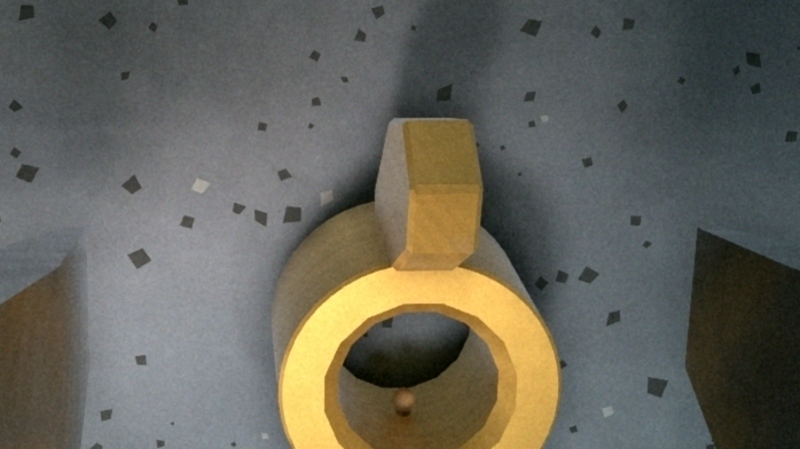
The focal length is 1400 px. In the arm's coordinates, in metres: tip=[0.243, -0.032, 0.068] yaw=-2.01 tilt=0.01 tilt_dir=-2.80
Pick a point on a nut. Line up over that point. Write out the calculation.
Nut: pixel (494, 371)
Spot straight below the gripper: (350, 194)
Gap right in the image ≈ 0.010 m
Gap up in the image ≈ -0.011 m
Image right, in the arm's axes = (cos(yaw), sin(yaw)) = (cos(-2.01), sin(-2.01)) = (-0.425, -0.905)
Image up, in the arm's axes = (-sin(yaw), cos(yaw)) = (0.905, -0.425)
Move = gap right × image right + gap up × image up = 0.010 × (-0.425, -0.905) + (-0.011) × (0.905, -0.425) = (-0.014, -0.004) m
Target = tip + move = (0.243, -0.032) + (-0.014, -0.004) = (0.229, -0.036) m
Distance to move = √((-0.014)² + (-0.004)²) = 0.015 m
Already lined up (within 0.02 m)? 0.015 < 0.02, so yes
